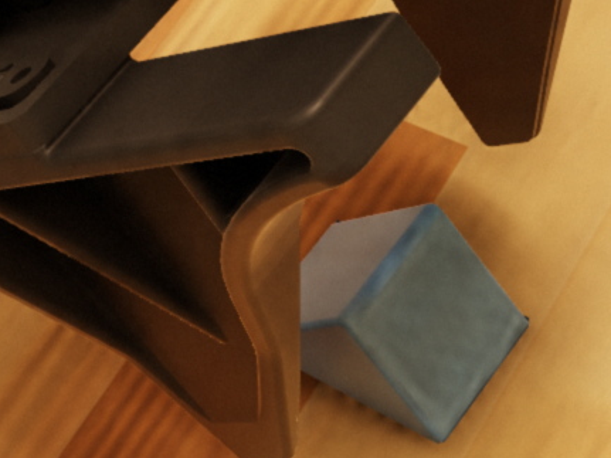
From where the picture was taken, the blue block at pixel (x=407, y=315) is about 41.3 centimetres away.
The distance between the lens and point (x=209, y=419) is 39.1 centimetres.
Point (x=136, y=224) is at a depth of 35.7 centimetres.
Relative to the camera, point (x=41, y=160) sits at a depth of 32.2 centimetres.
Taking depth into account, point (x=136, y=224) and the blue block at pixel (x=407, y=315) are 7.1 centimetres apart.
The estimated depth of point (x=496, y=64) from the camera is 42.2 centimetres.
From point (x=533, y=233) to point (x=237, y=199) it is 13.0 centimetres.
